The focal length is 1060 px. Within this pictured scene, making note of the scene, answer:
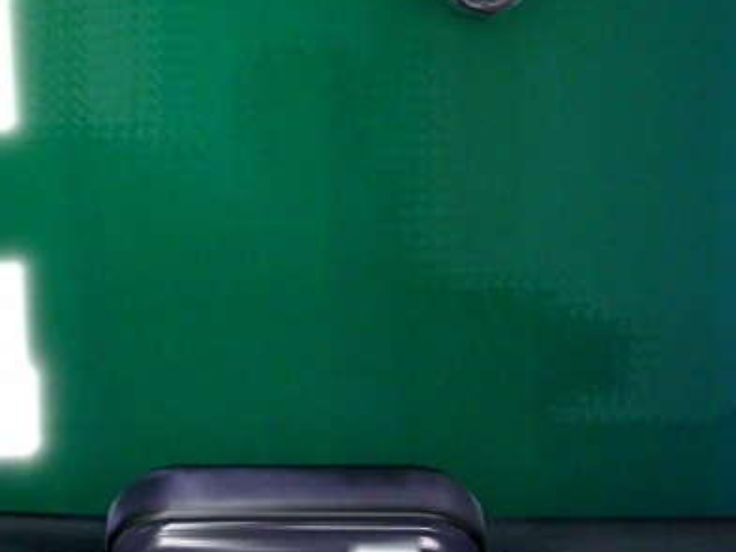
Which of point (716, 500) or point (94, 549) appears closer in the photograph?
point (94, 549)

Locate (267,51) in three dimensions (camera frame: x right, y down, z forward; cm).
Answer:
(-1.2, -2.8, 13.0)

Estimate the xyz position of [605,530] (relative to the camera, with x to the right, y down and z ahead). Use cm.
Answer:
(2.6, 2.8, 11.9)

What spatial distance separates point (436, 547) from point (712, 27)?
7.1 centimetres

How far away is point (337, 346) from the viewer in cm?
13.6

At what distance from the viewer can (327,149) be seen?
0.132 meters

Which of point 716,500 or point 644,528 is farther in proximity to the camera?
point 716,500

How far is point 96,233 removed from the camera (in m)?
0.132

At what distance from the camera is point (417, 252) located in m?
0.134

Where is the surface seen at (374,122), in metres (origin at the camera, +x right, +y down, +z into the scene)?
(0.001, -0.019, 0.132)

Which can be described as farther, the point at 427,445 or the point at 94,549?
the point at 427,445

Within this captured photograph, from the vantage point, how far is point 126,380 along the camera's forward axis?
0.135m

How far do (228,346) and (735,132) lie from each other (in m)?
0.069

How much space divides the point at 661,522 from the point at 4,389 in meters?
0.081

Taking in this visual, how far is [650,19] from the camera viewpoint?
132 mm

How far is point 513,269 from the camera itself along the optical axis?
135 mm

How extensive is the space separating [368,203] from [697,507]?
5.8 cm

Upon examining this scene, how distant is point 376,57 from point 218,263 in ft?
0.107

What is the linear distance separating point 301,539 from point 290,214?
42 mm

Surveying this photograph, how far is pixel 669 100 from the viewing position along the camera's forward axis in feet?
0.437

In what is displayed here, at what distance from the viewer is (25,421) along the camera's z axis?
0.135 metres
